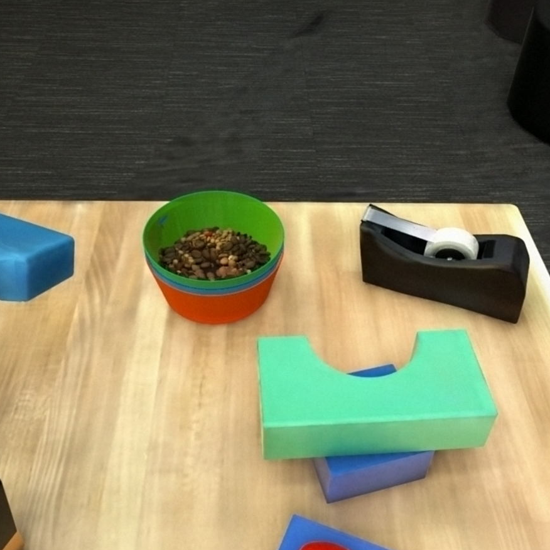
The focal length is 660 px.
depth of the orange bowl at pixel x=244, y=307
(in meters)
~0.559 m
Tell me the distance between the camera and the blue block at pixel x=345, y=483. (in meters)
~0.441 m
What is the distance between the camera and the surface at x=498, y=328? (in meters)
~0.577 m
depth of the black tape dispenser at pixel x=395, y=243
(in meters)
~0.574 m
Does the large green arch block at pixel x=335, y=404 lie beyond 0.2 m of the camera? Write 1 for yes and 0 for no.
1
